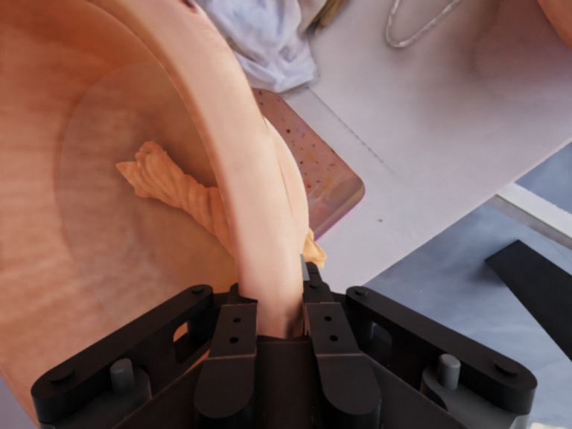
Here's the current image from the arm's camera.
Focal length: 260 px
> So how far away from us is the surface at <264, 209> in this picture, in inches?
About 3.7 in.
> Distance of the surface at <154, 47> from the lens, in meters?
It's about 0.100 m away.
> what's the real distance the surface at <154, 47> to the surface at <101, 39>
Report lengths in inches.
About 4.1 in.
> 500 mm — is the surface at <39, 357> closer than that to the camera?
Yep.
